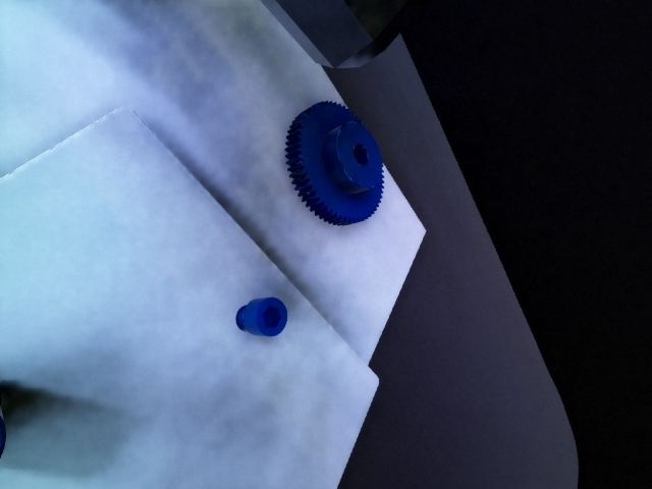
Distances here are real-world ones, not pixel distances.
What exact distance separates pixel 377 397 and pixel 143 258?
0.144 m

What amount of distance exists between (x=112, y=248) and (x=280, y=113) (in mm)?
101

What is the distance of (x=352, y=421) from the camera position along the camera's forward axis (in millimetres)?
153

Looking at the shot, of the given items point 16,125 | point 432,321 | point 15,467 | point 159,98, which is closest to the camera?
point 15,467

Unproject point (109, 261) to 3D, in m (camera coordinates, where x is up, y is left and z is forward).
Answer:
(-0.005, 0.060, 0.099)

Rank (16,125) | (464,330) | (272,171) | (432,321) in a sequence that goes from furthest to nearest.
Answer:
1. (464,330)
2. (432,321)
3. (272,171)
4. (16,125)

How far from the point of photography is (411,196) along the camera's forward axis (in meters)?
0.249

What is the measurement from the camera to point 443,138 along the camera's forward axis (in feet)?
0.976

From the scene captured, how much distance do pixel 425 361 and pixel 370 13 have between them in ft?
0.670

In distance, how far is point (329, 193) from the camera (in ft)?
0.557

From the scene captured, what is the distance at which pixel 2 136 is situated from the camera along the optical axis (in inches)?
3.87

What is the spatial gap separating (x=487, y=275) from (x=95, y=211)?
0.987 ft

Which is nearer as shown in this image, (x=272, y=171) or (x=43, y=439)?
(x=43, y=439)

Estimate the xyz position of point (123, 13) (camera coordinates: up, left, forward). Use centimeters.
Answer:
(8.1, 7.1, 12.6)

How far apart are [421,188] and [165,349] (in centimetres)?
20.6

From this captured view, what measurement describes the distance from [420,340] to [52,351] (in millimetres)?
194

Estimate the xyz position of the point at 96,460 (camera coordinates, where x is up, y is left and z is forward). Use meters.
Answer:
(-0.055, 0.058, 0.090)

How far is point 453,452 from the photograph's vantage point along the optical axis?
9.35 inches

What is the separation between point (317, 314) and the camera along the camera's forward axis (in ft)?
0.485

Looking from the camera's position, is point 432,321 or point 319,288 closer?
point 319,288

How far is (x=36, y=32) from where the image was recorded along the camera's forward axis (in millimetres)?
107

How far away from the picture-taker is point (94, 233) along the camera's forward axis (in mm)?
98

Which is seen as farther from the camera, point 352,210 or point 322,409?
point 352,210
